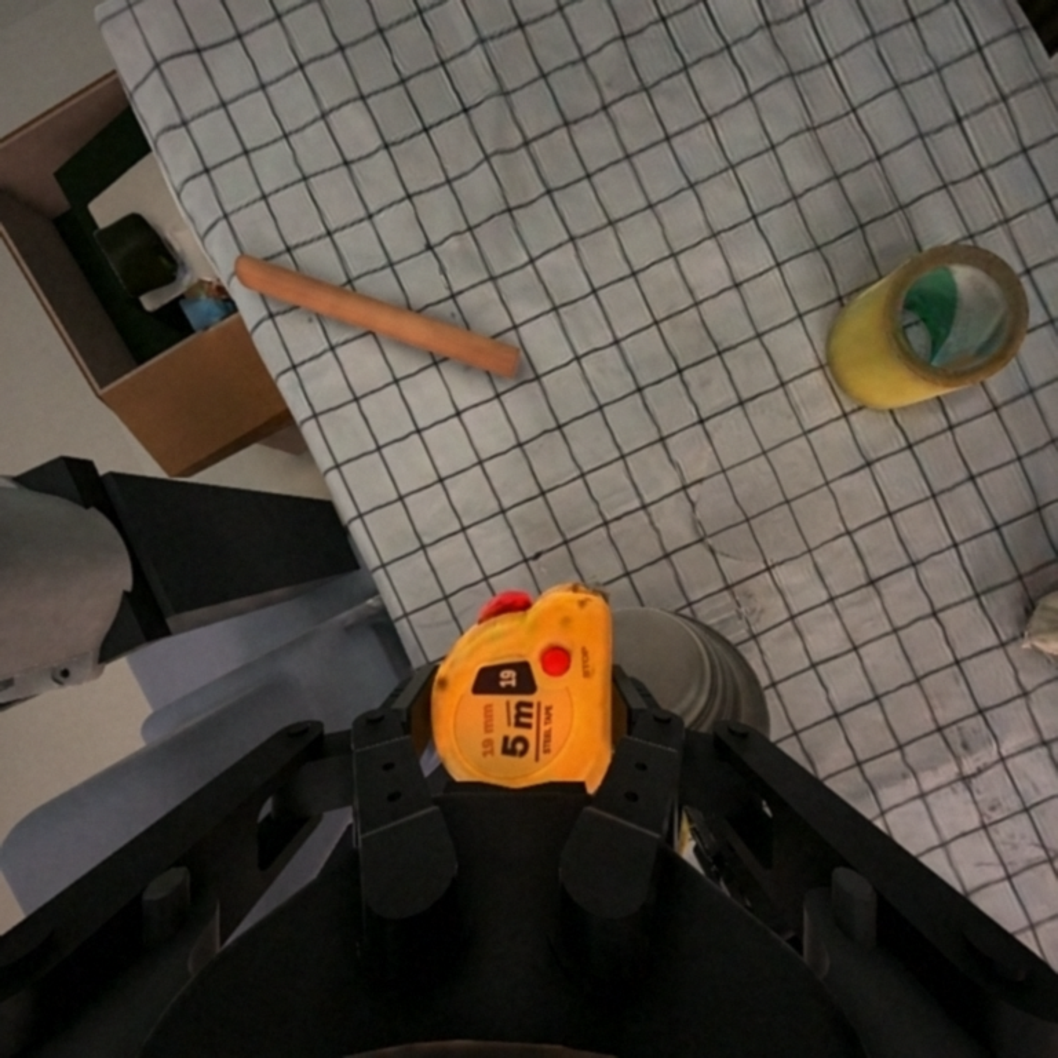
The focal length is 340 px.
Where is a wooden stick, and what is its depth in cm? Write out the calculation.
Pixel: (484, 353)
Opposite edges: (234, 267), (519, 364)
Span in pixels = √((519 - 234)² + (364 - 267)²) = 301 px
True span ≈ 24.2 cm
Distance from the camera = focal length · true span / span in pixels = 340 · 24.2 / 301 = 27.3 cm
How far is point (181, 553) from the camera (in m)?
0.332
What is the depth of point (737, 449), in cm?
30.0
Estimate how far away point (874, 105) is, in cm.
29.3
